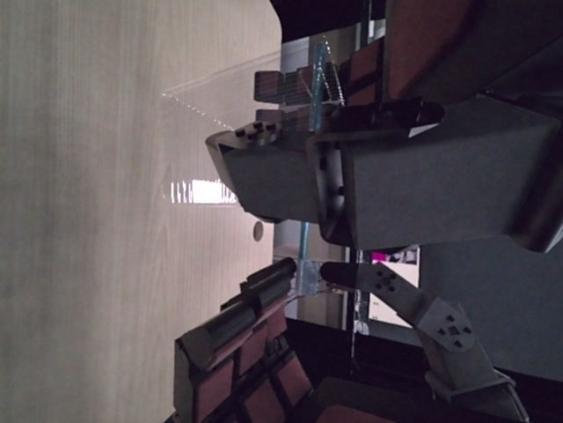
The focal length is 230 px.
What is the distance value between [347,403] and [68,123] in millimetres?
325

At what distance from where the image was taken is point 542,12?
0.184 feet

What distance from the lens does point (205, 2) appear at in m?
0.36

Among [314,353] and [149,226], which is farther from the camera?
[314,353]

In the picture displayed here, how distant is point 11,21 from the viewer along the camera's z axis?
17.8cm

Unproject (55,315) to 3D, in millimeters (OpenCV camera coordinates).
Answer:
(-205, 95, 210)

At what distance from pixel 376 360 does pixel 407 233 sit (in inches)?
56.65

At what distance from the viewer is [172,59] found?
0.31 metres

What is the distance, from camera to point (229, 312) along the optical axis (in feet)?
0.38

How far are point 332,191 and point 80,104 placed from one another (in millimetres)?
268

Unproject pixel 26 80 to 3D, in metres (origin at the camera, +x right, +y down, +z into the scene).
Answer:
(-0.206, -0.106, 0.187)

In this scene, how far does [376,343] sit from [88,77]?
4.737 ft

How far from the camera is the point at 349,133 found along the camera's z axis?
57mm

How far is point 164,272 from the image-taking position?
31.5cm

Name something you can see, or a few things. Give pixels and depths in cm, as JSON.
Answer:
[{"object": "light blue toothbrush", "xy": [307, 278], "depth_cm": 17.2}]

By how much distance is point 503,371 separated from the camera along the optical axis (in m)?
0.99

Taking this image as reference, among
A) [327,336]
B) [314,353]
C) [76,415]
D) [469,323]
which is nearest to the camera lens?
[469,323]

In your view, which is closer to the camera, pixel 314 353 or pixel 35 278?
pixel 35 278
